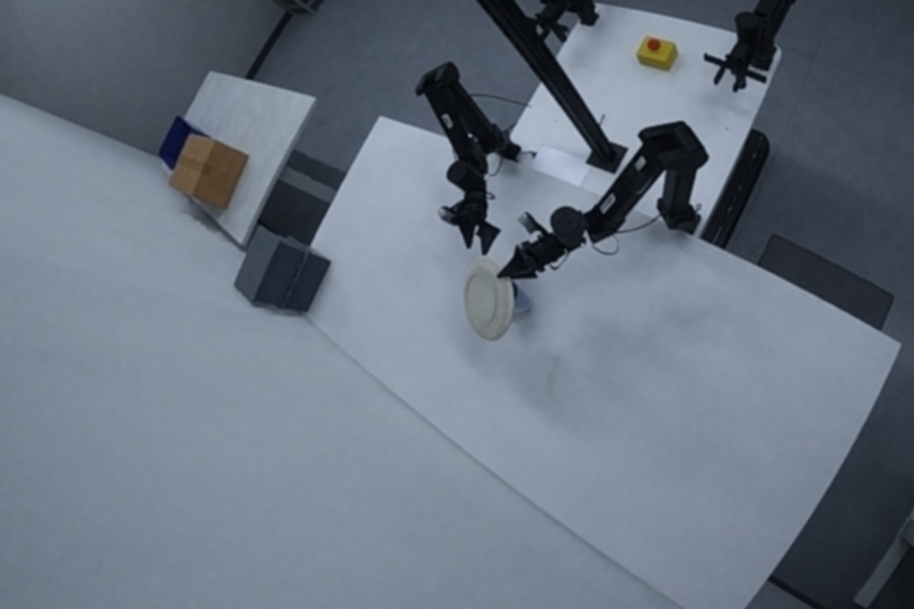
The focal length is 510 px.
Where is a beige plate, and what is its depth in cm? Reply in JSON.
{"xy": [489, 310], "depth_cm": 113.4}
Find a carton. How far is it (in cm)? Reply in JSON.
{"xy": [221, 173], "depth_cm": 215.7}
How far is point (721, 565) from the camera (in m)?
1.021
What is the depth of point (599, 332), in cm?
126.8
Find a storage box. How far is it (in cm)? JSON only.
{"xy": [307, 278], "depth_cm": 171.9}
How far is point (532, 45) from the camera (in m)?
0.887
